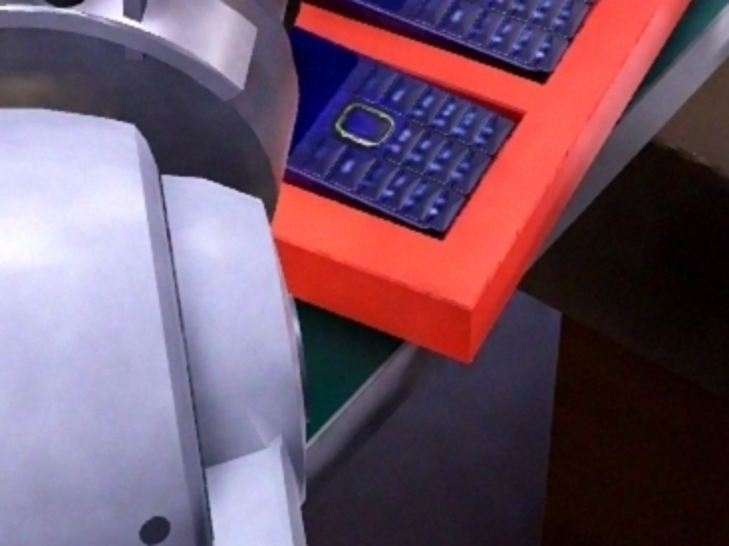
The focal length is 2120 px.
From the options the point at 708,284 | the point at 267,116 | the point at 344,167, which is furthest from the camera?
the point at 708,284

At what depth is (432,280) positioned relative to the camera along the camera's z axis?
609 millimetres

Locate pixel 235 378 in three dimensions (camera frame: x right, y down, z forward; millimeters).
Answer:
(-20, 17, 333)

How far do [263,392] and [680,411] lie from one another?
2.629ft

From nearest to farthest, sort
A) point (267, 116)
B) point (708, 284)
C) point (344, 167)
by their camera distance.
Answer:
1. point (267, 116)
2. point (344, 167)
3. point (708, 284)

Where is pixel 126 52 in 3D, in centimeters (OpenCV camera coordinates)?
(-4.1, -3.8, 36.1)

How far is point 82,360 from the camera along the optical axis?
0.32 meters

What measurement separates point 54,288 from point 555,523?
0.98 meters

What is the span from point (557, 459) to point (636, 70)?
56.5 centimetres

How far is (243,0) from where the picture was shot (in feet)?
1.26

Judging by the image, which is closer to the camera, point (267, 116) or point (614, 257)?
point (267, 116)

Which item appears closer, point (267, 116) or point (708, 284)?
point (267, 116)

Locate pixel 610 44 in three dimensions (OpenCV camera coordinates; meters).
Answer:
(0.078, -0.072, 0.669)

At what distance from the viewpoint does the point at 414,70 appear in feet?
2.18

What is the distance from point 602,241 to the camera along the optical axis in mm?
1013

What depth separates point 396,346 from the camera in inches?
24.81

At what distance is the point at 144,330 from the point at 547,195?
12.92 inches

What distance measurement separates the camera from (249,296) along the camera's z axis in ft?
1.10

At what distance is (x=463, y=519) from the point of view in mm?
1419

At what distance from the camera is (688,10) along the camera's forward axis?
28.35 inches

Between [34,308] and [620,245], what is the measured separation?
0.71 meters
